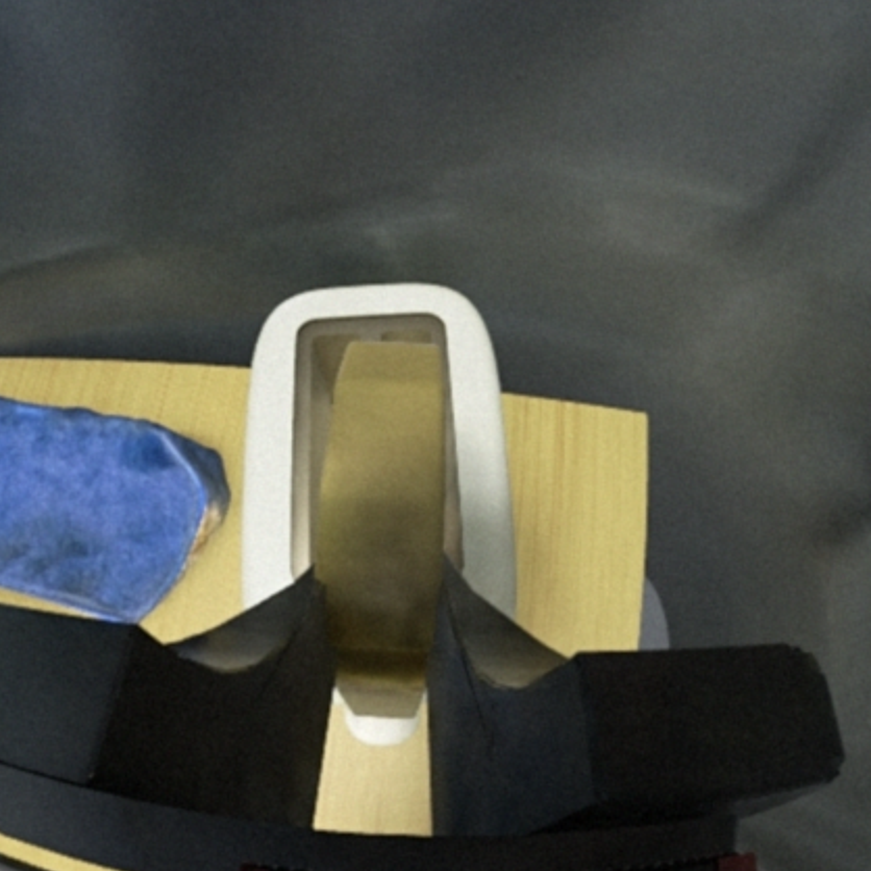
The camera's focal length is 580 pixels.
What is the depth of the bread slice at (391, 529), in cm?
11.5
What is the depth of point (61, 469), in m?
0.441
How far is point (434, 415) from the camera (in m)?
0.124
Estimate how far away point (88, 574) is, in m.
0.445
